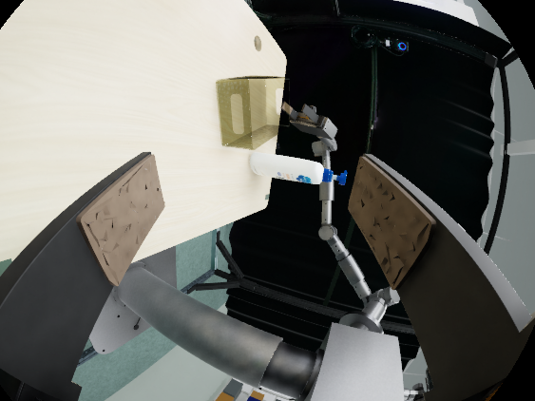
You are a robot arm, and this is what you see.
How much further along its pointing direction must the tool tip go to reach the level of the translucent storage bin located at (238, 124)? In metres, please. Still 0.438 m.
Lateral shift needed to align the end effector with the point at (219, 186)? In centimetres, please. My estimate is 8.4 cm left.
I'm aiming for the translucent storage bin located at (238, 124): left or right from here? Should be left.
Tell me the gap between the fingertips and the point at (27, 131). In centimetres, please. Roughly 24.4 cm.
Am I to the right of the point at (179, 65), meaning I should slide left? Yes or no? Yes.
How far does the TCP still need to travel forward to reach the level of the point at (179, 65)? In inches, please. Roughly 11.2 in ahead of the tips.
